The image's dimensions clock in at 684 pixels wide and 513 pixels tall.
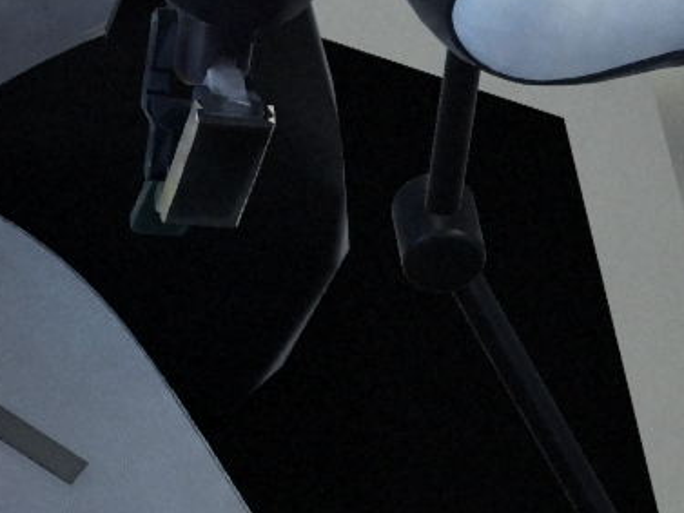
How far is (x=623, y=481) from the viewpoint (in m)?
4.048

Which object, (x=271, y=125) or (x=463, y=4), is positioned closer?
(x=463, y=4)

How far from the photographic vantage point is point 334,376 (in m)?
3.970

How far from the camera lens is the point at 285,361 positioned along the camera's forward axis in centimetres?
395.4

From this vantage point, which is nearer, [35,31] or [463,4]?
[463,4]

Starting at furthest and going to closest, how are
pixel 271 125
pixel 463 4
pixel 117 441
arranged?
pixel 117 441
pixel 271 125
pixel 463 4

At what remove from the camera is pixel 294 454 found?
387.7cm

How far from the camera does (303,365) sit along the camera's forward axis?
3.962 metres

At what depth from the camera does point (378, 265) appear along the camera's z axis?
410.2 centimetres

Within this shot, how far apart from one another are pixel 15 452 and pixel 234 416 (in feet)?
3.010

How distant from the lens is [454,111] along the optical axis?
240.7cm

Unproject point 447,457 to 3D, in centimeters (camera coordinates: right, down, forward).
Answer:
(7.6, 14.6, 396.3)

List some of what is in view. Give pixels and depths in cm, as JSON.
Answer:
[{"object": "dark grey strip", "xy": [69, 464], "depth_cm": 297.5}]

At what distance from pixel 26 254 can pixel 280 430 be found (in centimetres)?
80.8

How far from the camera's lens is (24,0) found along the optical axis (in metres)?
3.018

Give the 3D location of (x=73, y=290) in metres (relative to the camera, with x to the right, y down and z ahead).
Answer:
(-0.152, 0.020, 3.093)

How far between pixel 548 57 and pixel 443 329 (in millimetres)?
2201

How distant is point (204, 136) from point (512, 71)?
17.7cm
